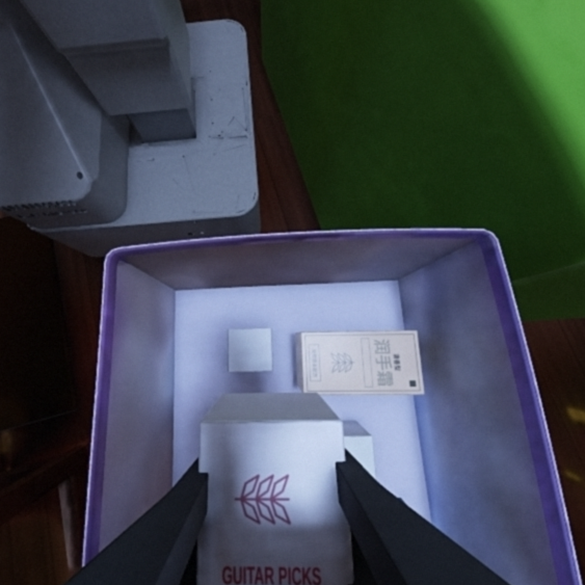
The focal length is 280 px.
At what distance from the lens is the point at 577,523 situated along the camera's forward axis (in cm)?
78.0

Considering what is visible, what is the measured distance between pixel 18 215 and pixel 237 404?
635mm

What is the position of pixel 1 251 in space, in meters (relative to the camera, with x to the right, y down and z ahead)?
(-0.849, -0.122, 0.696)

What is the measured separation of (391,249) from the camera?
8.38 inches

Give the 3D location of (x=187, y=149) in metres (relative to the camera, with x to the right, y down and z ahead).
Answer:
(-0.235, -0.314, 0.570)

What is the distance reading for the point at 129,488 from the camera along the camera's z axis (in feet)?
0.60

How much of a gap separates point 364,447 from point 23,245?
995 millimetres

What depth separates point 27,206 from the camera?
430 millimetres

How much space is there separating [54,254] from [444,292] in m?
0.96

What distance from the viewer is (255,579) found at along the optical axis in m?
0.07

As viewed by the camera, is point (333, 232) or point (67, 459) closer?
point (333, 232)

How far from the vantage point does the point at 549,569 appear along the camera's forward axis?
0.578ft

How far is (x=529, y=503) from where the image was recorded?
0.18 metres

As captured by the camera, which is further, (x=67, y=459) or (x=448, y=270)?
(x=67, y=459)

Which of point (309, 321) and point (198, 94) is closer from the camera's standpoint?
point (309, 321)

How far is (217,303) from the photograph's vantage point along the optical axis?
0.28 metres

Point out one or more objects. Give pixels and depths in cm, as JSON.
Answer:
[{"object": "white box", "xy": [284, 470], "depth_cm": 7.6}, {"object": "beige box", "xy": [372, 349], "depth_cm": 24.3}]

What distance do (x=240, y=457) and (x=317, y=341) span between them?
16.8cm
